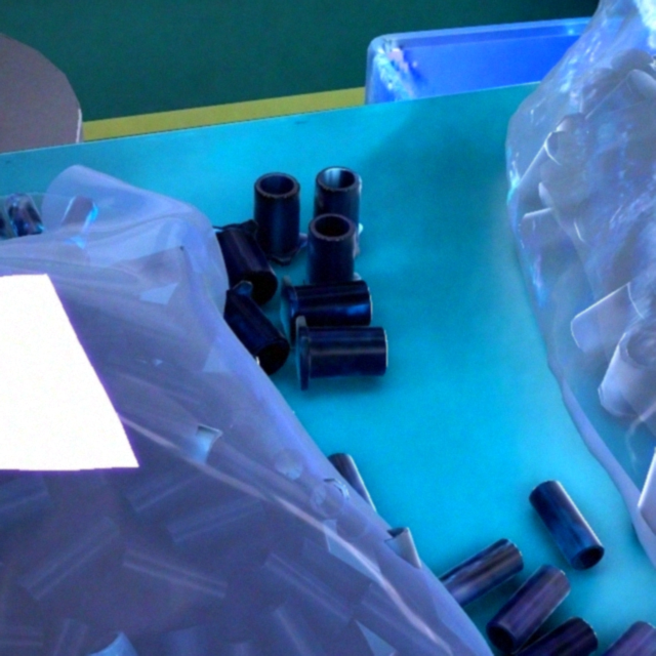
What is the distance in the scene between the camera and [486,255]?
56.2cm

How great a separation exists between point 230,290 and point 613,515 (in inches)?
6.57

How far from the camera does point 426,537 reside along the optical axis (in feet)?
1.445

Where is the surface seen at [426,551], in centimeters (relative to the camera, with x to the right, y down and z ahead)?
(3.3, 7.5, 43.6)

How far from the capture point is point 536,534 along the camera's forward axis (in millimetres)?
444

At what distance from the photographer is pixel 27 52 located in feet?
5.130

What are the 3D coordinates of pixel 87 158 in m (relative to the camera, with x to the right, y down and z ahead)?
(-0.113, -0.079, 0.606)

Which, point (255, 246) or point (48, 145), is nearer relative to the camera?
point (255, 246)

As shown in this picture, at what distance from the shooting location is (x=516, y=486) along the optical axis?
0.460 meters

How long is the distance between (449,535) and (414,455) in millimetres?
38

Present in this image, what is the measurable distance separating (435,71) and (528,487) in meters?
0.812

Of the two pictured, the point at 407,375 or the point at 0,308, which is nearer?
the point at 0,308

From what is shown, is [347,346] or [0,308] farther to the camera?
[347,346]

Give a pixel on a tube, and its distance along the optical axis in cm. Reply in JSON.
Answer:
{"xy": [483, 565], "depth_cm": 41.6}

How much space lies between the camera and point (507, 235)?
57.4 cm

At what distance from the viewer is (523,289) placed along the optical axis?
0.545m

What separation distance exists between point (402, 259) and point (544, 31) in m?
0.730

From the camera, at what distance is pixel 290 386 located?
494mm

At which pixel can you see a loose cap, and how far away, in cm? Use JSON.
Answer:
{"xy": [369, 354], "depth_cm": 48.5}
